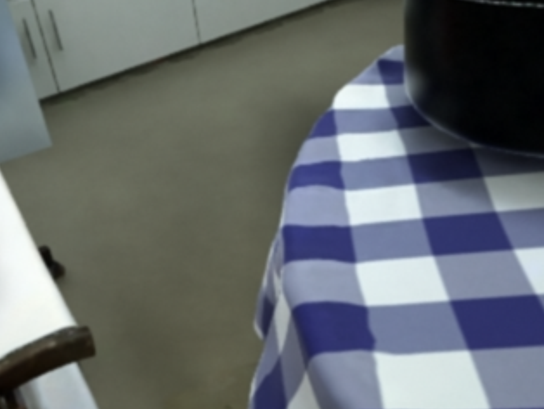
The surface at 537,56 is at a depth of 46.1 cm.
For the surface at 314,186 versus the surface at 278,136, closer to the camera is the surface at 314,186.
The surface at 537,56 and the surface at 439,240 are 12.3 cm apart.
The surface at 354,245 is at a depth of 44.7 cm.
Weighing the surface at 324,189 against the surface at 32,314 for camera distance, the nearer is the surface at 324,189.
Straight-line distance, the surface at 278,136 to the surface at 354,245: 179.9 cm.
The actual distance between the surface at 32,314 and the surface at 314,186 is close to 33.2 cm.
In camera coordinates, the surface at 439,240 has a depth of 44.3 cm.
